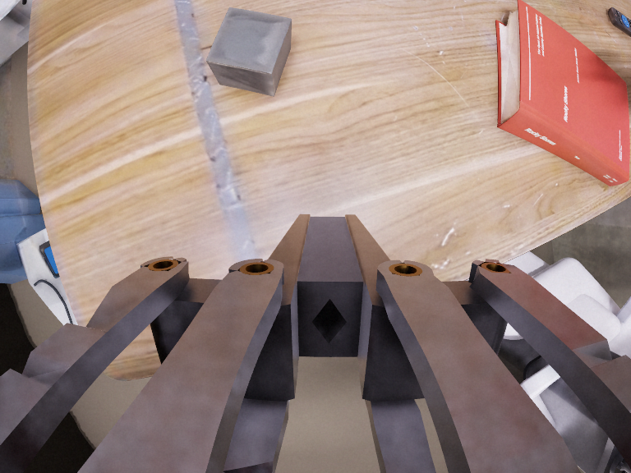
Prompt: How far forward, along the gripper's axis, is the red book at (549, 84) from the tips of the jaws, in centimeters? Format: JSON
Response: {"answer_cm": 17.7}

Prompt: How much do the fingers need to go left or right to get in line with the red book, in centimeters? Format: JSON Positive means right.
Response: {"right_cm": 24.8}

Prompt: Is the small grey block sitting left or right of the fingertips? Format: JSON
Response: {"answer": "left"}

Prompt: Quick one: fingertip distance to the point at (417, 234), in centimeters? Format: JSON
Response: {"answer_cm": 19.4}

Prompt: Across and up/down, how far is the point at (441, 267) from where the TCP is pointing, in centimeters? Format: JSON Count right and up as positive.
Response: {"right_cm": 11.7, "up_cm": -7.6}

